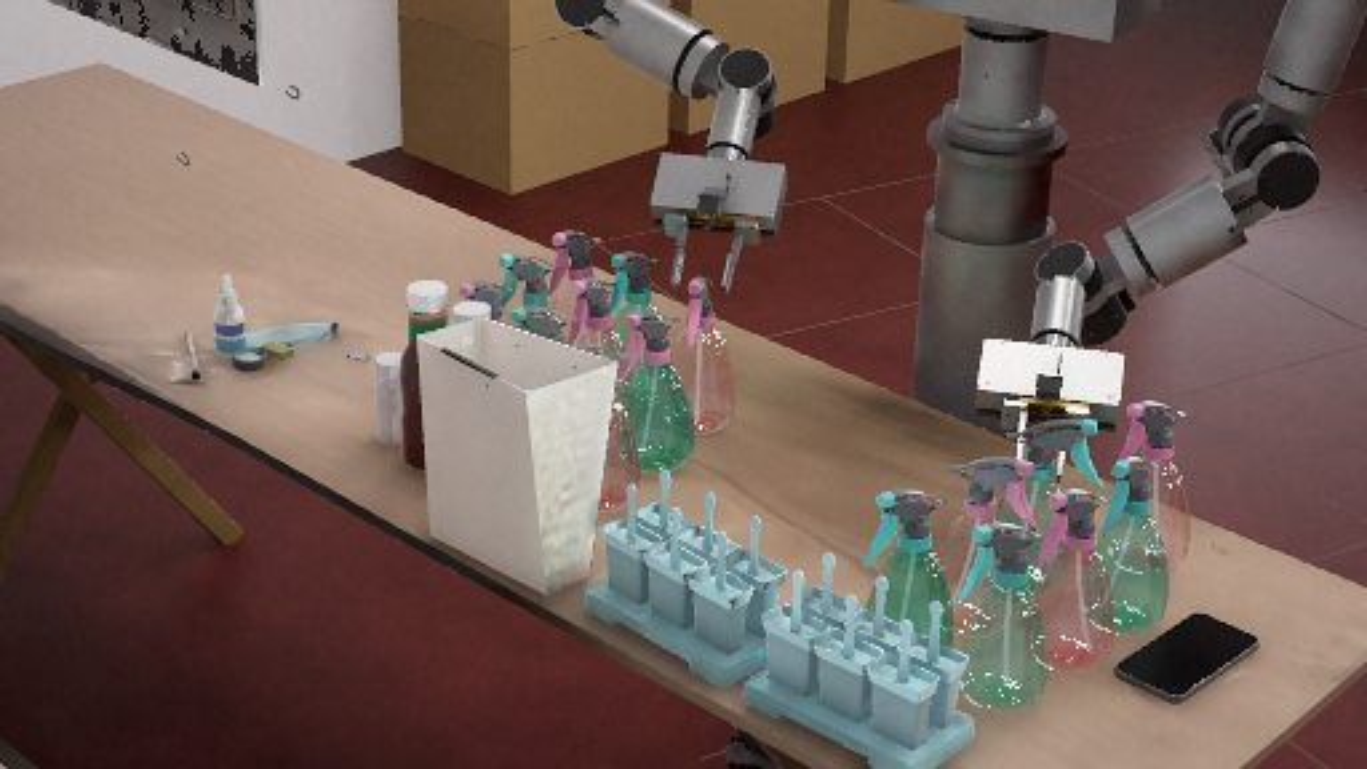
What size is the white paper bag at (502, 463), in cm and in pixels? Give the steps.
Real size ~ 24.8 cm
Edges: (489, 565), (521, 328)
Size in pixels = sqrt((521 - 489)**2 + (565 - 328)**2) = 239 px
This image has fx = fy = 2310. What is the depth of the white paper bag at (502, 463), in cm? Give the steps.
Distance = focal length * real size / size in pixels = 2310 * 24.8 / 239 = 239.7 cm
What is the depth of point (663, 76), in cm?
280.4
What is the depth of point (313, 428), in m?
2.674
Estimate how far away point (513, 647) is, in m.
3.647
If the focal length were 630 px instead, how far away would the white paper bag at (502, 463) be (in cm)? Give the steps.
Distance = focal length * real size / size in pixels = 630 * 24.8 / 239 = 65.4 cm
